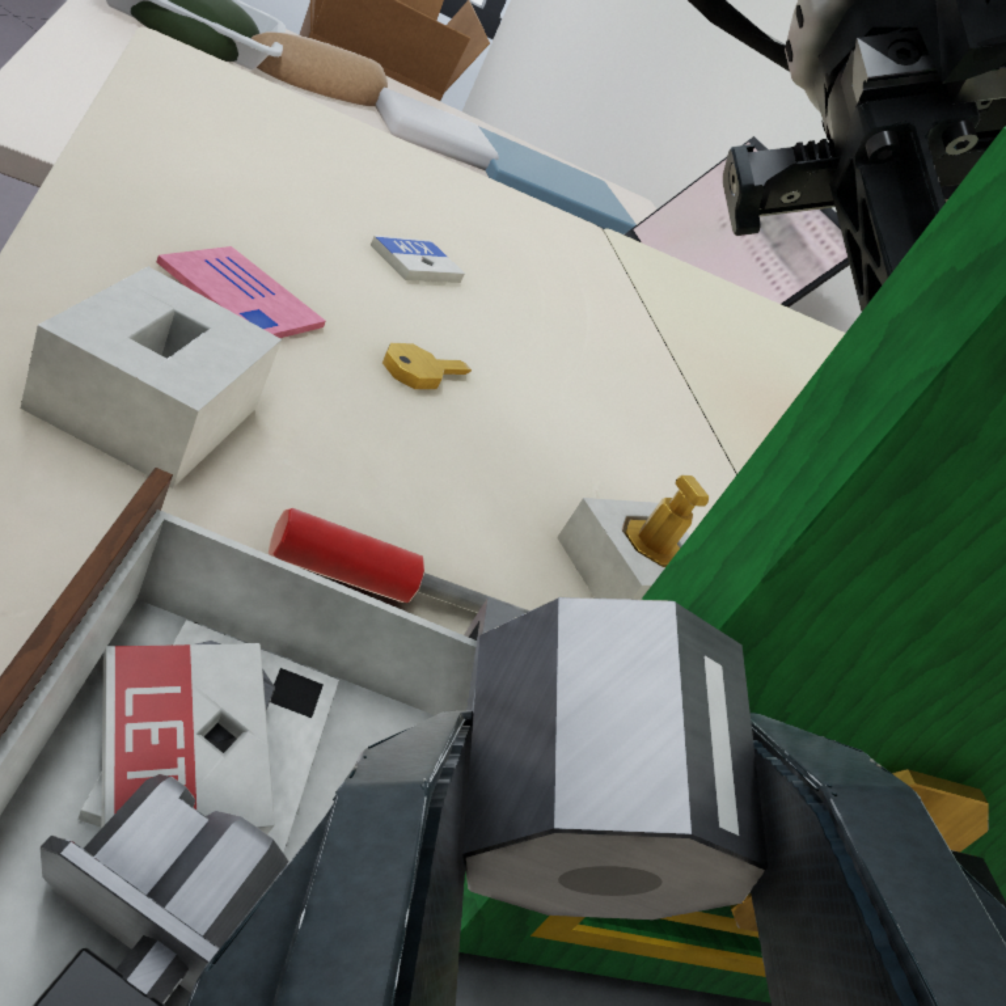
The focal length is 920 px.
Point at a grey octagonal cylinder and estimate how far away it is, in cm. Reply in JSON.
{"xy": [663, 715], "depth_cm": 8.5}
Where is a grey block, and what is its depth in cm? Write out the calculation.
Pixel: (123, 381)
Endpoints: (48, 318), (242, 420)
Span in pixels = √((242 - 48)² + (420 - 318)²) = 219 px
Actual span ≈ 7.4 cm
Depth = focal length · actual span / span in pixels = 920 · 7.4 / 219 = 31.1 cm
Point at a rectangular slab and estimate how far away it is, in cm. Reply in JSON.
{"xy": [410, 254], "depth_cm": 54.0}
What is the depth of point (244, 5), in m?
1.197
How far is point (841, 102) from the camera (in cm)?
18.2
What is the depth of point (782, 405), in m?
0.669
